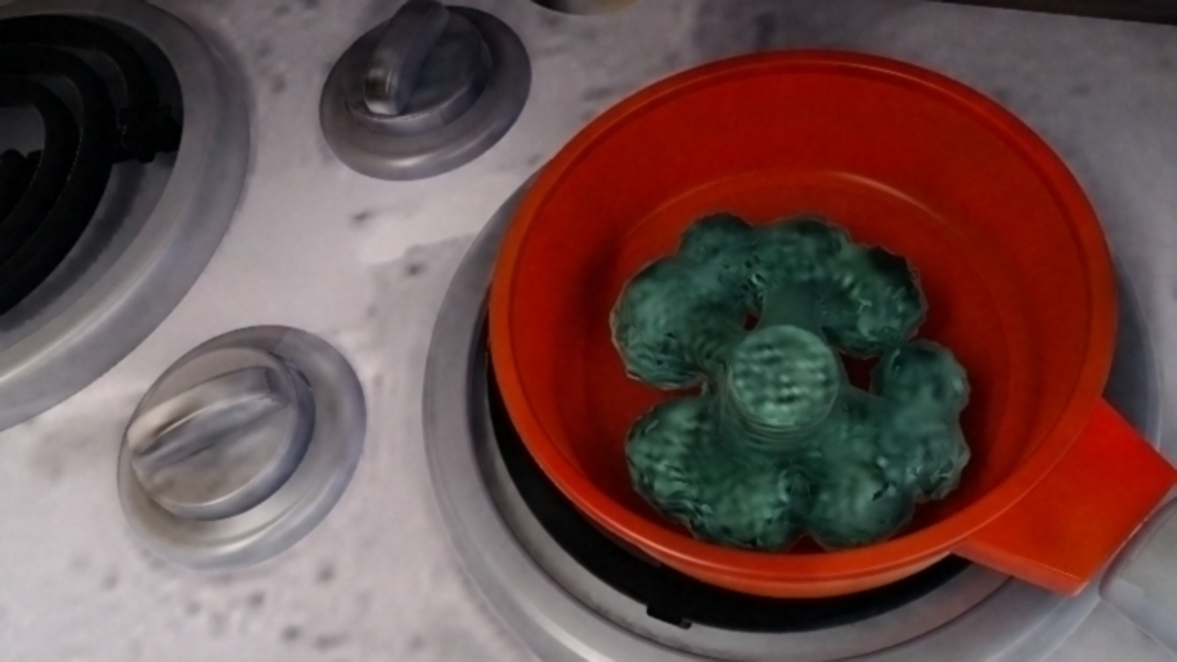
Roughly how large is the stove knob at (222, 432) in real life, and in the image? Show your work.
Actual size ≈ 3.6 cm
Opposite edges: (155, 500), (289, 366)
Size in the image = √((289 - 155)² + (500 - 366)²) = 190 px
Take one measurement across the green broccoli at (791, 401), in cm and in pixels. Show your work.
Actual size ≈ 5.0 cm
Opposite edges: (782, 217), (799, 539)
Size in the image = √((799 - 782)² + (539 - 217)²) = 322 px
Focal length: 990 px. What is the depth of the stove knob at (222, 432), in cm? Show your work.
Distance = focal length · actual size / size in the image = 990 · 3.6 / 190 = 18.8 cm
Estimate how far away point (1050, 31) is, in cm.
21.9
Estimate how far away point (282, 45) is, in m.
0.27
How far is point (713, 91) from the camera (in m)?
0.17
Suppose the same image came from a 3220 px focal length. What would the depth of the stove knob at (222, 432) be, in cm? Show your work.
Distance = focal length · actual size / size in the image = 3220 · 3.6 / 190 = 61.0 cm
